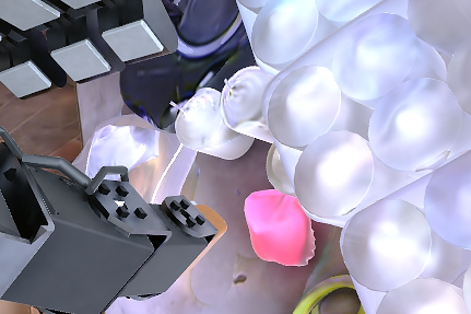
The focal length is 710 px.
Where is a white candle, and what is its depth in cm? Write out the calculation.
Position in the image: (232, 144)
Edge pixels: (188, 100), (231, 159)
Size in the image = √((231 − 188)² + (159 − 100)²) = 73 px
Physical size ≈ 4.8 cm
Depth = focal length × physical size ÷ size in the image = 710 × 4.8 ÷ 73 = 46.7 cm
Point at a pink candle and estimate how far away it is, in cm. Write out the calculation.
Position in the image: (279, 213)
Edge pixels: (271, 189), (289, 265)
Size in the image = √((289 − 271)² + (265 − 189)²) = 78 px
Physical size ≈ 4.4 cm
Depth = focal length × physical size ÷ size in the image = 710 × 4.4 ÷ 78 = 40.1 cm
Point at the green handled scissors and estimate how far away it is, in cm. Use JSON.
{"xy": [319, 292], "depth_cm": 38.9}
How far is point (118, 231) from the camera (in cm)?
21.7
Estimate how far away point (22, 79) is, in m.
0.404
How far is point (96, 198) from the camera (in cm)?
21.4
